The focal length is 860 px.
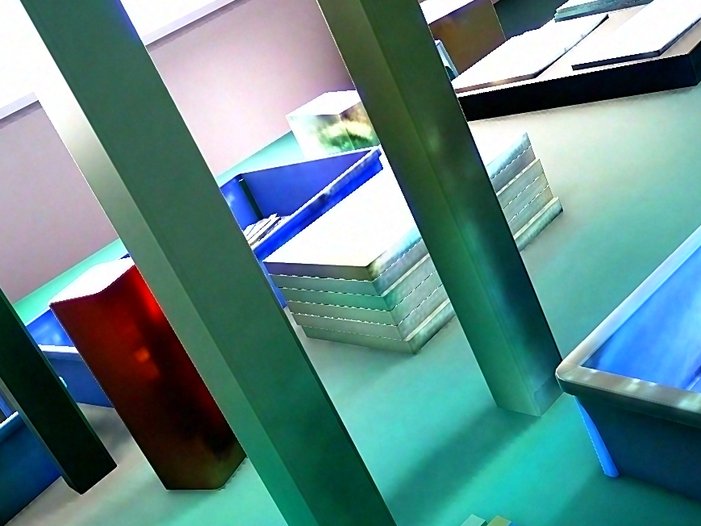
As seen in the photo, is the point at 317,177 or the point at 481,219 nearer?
the point at 481,219

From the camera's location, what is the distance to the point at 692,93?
0.98 m

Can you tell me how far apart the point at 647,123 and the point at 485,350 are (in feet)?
1.63

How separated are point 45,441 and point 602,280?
1.605ft

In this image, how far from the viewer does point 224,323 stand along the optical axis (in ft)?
1.41

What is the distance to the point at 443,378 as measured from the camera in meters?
0.67

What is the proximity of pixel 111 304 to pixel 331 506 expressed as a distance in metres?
0.23

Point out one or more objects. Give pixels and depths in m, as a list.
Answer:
- black tray (561,91): 1.122 m

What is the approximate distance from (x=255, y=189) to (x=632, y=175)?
0.57 metres

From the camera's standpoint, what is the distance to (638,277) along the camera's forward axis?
2.233 ft

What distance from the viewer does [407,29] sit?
493 millimetres

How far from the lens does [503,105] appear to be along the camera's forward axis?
119.9 cm

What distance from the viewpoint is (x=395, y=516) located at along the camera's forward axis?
55.3cm

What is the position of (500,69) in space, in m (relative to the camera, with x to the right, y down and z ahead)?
(0.220, -0.283, 1.249)

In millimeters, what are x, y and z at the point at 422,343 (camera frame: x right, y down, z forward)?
(61, 68, 729)

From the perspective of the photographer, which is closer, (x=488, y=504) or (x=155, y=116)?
(x=155, y=116)

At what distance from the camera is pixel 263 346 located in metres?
0.44

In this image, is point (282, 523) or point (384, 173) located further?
point (384, 173)
